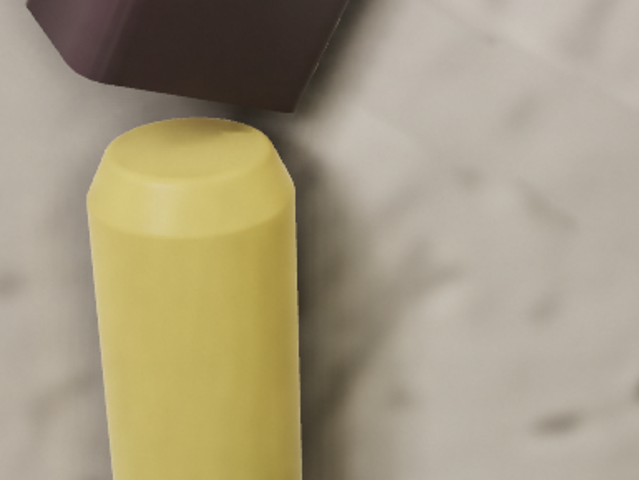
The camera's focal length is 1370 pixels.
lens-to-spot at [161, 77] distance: 8 cm
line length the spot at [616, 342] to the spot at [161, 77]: 4 cm
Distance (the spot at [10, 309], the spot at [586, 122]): 4 cm
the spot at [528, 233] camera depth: 9 cm
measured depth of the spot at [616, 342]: 10 cm
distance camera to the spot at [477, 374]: 10 cm
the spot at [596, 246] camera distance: 10 cm
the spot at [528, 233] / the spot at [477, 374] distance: 1 cm
